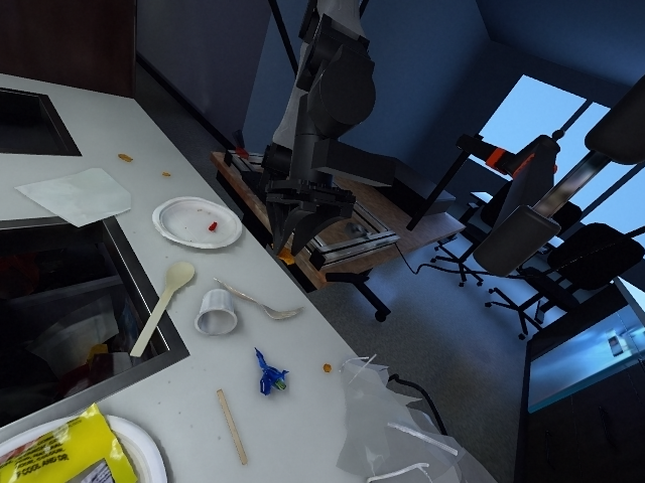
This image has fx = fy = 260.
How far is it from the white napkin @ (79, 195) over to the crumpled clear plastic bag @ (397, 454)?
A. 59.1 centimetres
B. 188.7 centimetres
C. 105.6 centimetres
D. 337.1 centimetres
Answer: A. 59.1 centimetres
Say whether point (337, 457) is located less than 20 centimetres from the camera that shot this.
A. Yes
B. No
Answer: B. No
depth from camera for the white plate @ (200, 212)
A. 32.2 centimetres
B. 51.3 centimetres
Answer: B. 51.3 centimetres
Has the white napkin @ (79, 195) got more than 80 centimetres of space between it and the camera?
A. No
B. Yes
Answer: A. No
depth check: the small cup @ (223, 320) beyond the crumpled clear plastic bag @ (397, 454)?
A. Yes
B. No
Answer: A. Yes
